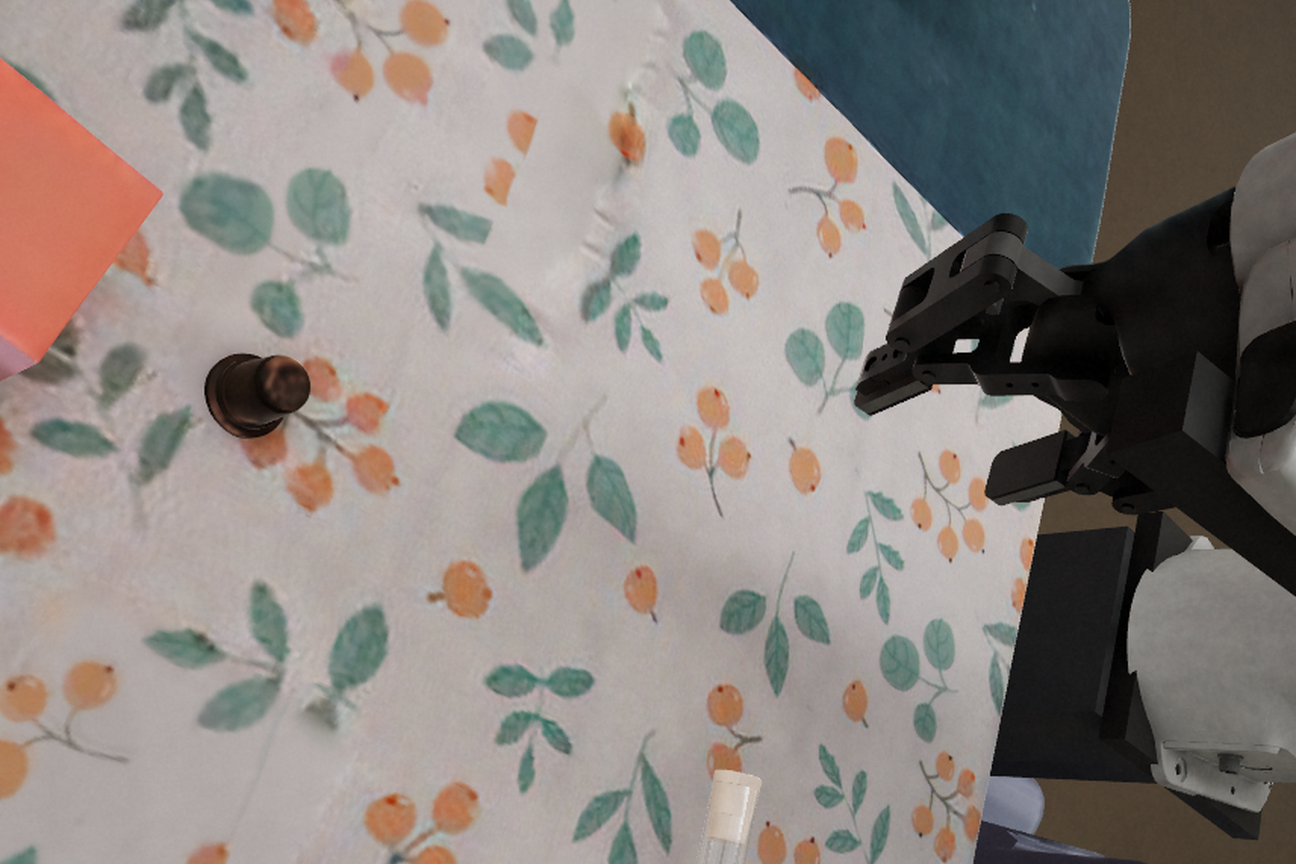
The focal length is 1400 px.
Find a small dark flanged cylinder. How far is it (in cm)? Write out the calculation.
Location: (239, 383)
Edges: (204, 395), (308, 395)
Size in pixels = 308 - 204 = 104 px
Real size ≈ 4.0 cm
Depth = focal length · real size / size in pixels = 1400 · 4.0 / 104 = 53.8 cm
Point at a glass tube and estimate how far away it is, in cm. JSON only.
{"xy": [729, 832], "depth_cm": 56.5}
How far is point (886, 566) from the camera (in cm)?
79.3
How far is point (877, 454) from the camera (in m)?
0.795
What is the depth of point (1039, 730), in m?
1.002
